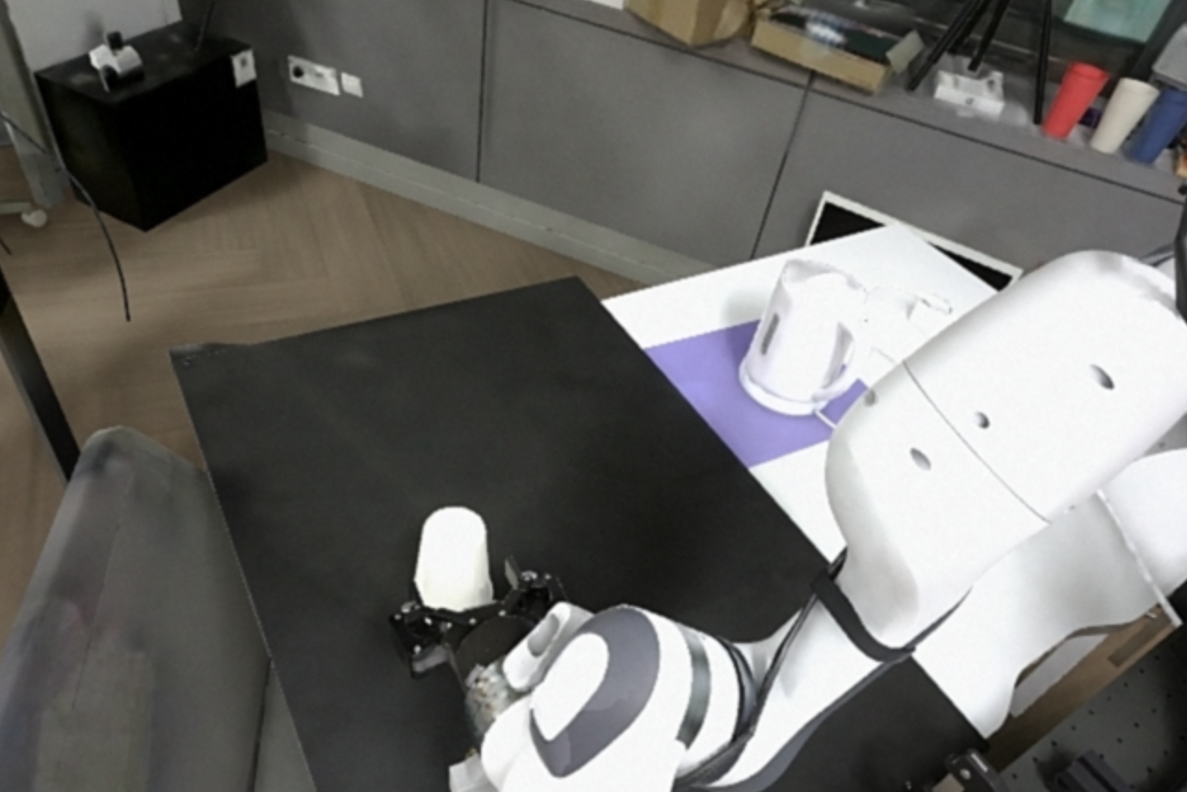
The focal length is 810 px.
In the real world, how wide is the white electric kettle at [792, 363]? Measure in metres.
Answer: 0.15 meters
Which has the lower depth value, the blue tumbler at [1167, 105] or the white electric kettle at [792, 363]?
Answer: the white electric kettle
Depth of the red tumbler at [1074, 103] from the viewer? Measure in metres.
Answer: 1.89 meters
Which of the purple mat at [758, 426] and the tripod is at the greater distance from the camera?
Answer: the tripod
